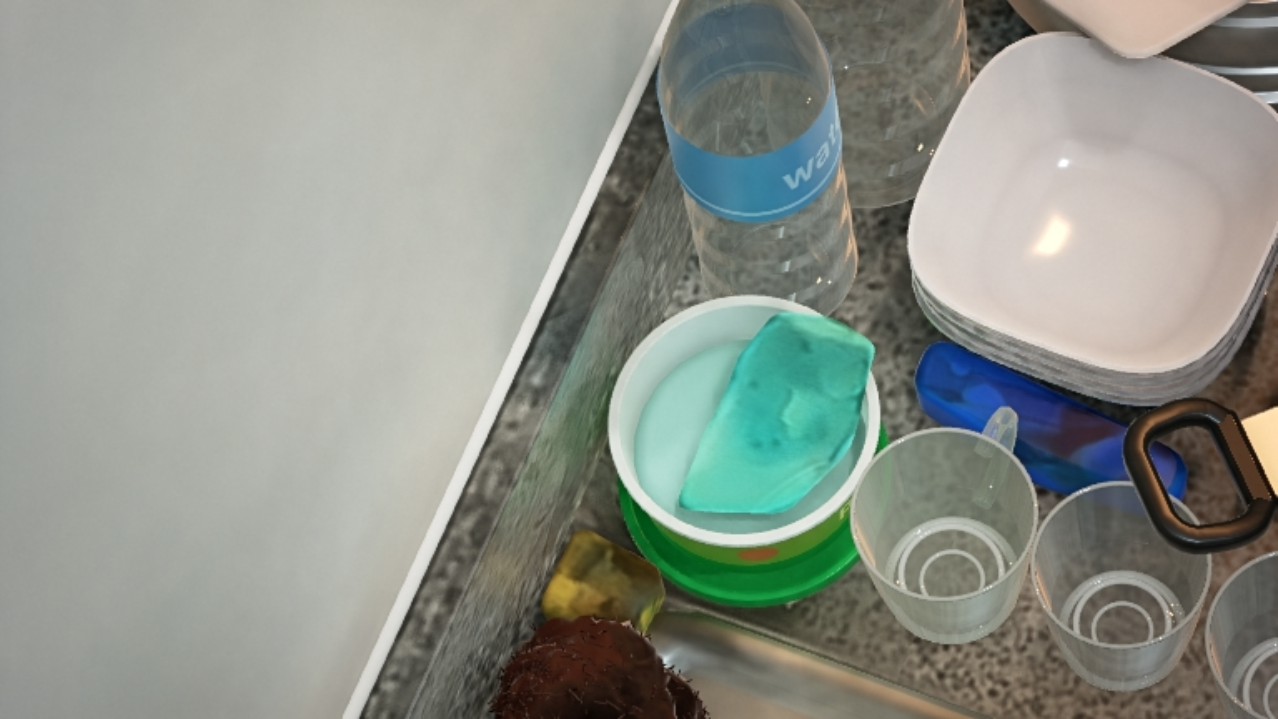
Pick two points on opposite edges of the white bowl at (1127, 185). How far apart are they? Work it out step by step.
Actual span ≈ 15.2 cm
Edge pixels: (940, 141), (1266, 263)
Span in the image = √((1266 - 940)² + (263 - 141)²) = 348 px
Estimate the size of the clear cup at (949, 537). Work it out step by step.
Actual span ≈ 9.9 cm
Edge pixels: (923, 429), (975, 640)
Span in the image = √((975 - 923)² + (640 - 429)²) = 217 px
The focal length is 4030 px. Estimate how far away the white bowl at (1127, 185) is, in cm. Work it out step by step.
Distance from the camera = focal length × actual span / span in the image = 4030 × 15.2 / 348 = 176.0 cm
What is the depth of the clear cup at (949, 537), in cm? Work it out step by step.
Distance from the camera = focal length × actual span / span in the image = 4030 × 9.9 / 217 = 183.9 cm
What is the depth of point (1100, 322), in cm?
177.6
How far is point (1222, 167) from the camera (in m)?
1.784
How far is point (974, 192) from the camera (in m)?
1.788
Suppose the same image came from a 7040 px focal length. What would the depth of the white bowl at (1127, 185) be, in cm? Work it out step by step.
Distance from the camera = focal length × actual span / span in the image = 7040 × 15.2 / 348 = 307.5 cm
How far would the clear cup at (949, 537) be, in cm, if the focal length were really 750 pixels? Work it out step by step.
Distance from the camera = focal length × actual span / span in the image = 750 × 9.9 / 217 = 34.2 cm
